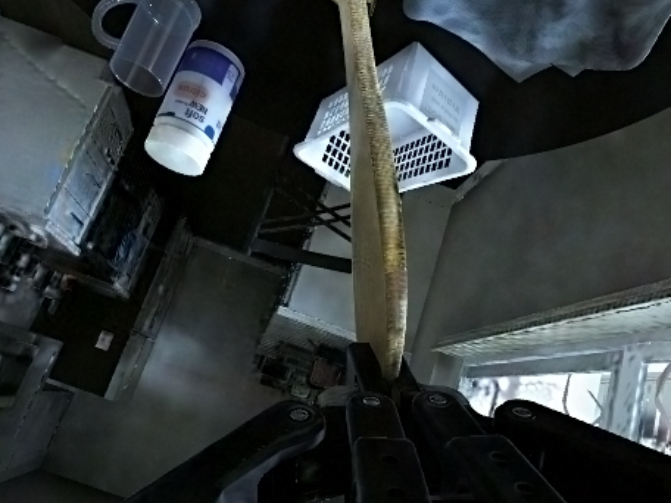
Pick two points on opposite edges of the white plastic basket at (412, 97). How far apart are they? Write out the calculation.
True span ≈ 20.9 cm
Opposite edges: (418, 42), (444, 179)
Span in pixels = √((444 - 418)² + (179 - 42)²) = 139 px
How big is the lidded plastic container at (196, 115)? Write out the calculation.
True span ≈ 23.0 cm
Opposite edges: (167, 168), (224, 47)
Span in pixels = √((224 - 167)² + (168 - 47)²) = 134 px
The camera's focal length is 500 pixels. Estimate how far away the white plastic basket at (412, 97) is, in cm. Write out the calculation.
Depth = focal length · true span / span in pixels = 500 · 20.9 / 139 = 75.2 cm
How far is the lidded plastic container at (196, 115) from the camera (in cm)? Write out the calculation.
Depth = focal length · true span / span in pixels = 500 · 23.0 / 134 = 85.8 cm
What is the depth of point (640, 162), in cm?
117.4
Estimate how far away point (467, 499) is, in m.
0.095
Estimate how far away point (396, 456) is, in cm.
9.4
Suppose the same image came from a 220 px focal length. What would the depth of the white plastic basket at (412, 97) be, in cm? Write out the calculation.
Depth = focal length · true span / span in pixels = 220 · 20.9 / 139 = 33.1 cm
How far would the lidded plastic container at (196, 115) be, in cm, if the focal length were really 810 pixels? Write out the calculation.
Depth = focal length · true span / span in pixels = 810 · 23.0 / 134 = 139.0 cm
